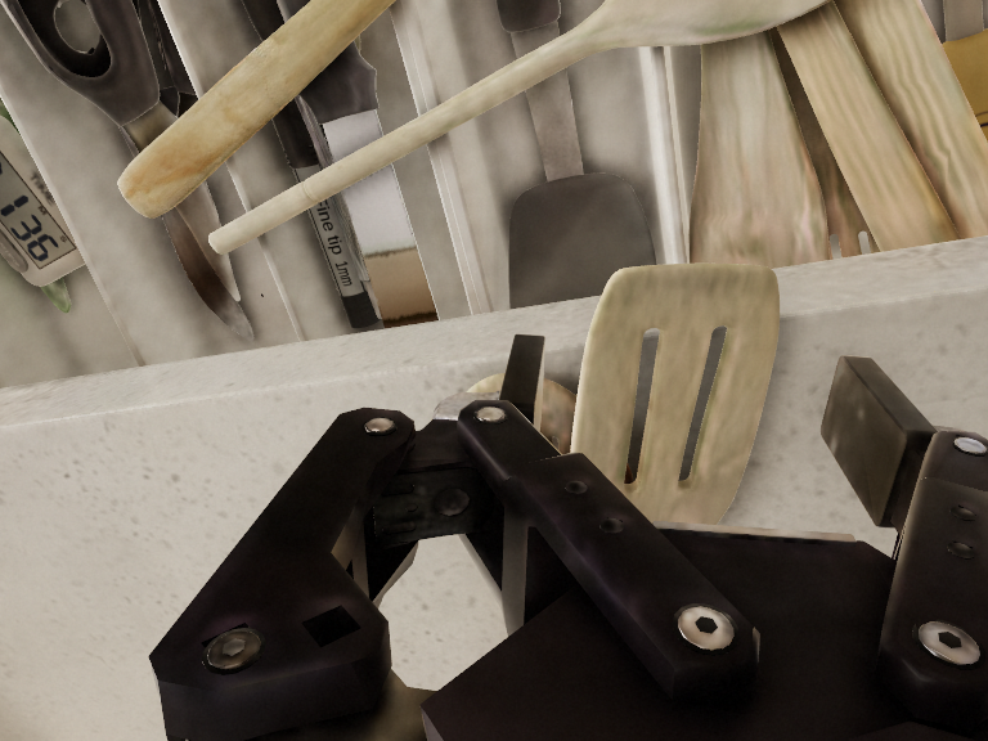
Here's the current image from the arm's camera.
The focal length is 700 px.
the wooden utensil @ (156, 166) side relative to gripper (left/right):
left
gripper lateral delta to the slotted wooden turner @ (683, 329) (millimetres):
right by 4
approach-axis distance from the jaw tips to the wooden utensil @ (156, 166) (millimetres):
151
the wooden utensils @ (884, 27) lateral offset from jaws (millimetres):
right by 87
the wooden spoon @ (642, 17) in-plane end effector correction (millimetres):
left by 3, then up by 82
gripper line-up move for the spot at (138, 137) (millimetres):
left by 232, then up by 33
